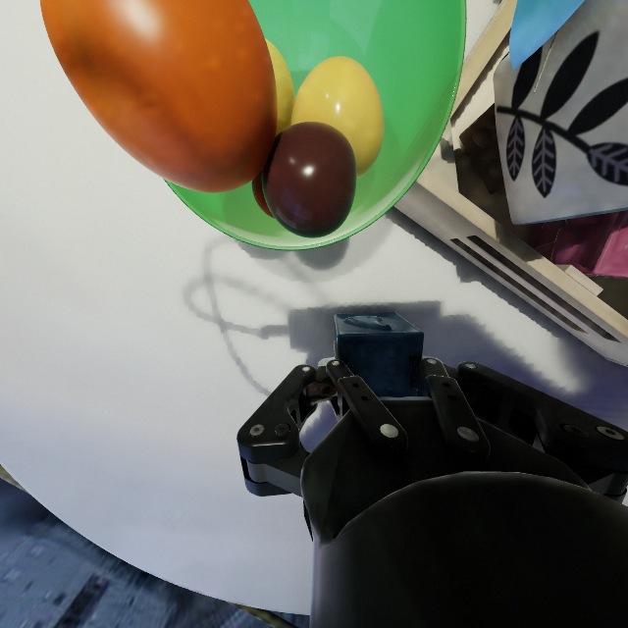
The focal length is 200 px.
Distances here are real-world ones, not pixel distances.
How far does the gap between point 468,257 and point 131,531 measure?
0.594m

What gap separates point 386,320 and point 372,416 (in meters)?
0.101

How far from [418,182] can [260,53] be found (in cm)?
9.9

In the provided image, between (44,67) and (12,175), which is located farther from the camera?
(12,175)

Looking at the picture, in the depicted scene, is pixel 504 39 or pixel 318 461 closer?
pixel 318 461

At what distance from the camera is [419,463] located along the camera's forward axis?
0.209 feet

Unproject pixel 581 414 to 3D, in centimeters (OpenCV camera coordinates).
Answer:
(10.1, 3.8, 7.5)

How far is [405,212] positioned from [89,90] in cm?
18.2

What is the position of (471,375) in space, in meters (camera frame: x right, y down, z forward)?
(0.084, 0.033, 0.106)

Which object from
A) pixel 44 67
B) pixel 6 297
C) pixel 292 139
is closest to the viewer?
pixel 292 139

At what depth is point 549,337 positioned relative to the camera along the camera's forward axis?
0.195 meters

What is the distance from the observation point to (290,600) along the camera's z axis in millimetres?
339

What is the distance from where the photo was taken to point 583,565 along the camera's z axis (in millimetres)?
25

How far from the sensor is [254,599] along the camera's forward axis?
1.129 feet

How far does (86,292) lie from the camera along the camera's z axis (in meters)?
0.210

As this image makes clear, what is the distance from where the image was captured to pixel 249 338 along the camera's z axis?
8.41 inches

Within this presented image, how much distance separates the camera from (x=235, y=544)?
1.008 feet
